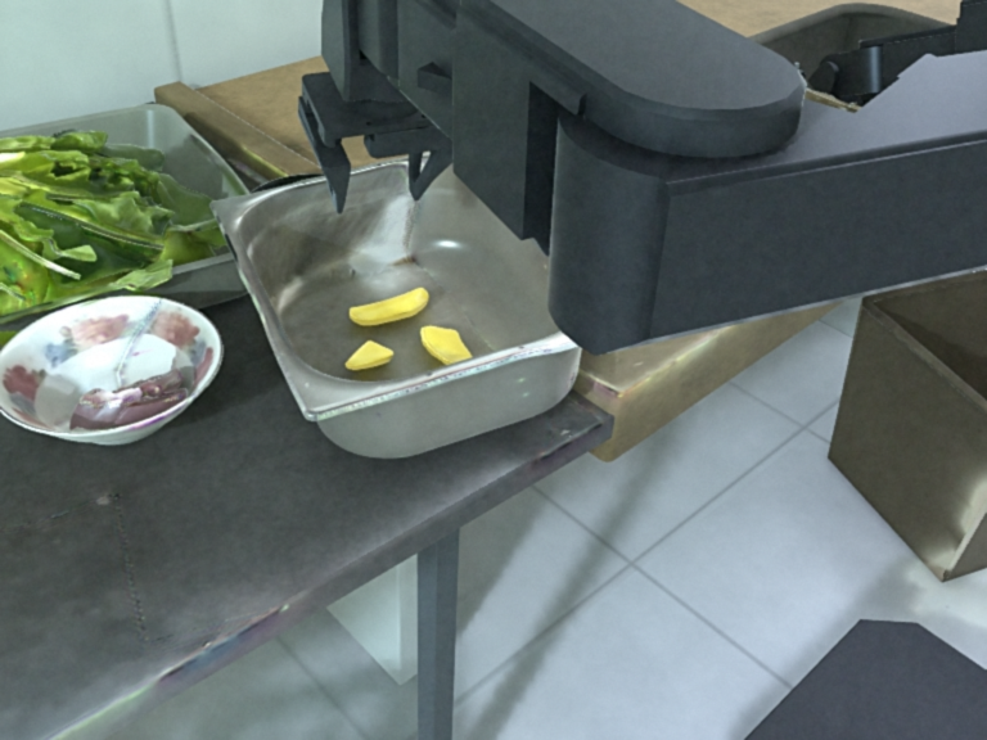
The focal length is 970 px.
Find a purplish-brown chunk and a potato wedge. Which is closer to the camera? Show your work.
Purplish-brown chunk: pixel (107, 410), depth ≈ 75.1 cm
Potato wedge: pixel (436, 341), depth ≈ 84.0 cm
Depths: 75.1 < 84.0
Answer: purplish-brown chunk
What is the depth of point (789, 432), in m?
2.20
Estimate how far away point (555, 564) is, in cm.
187.0
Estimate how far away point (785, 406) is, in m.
2.27
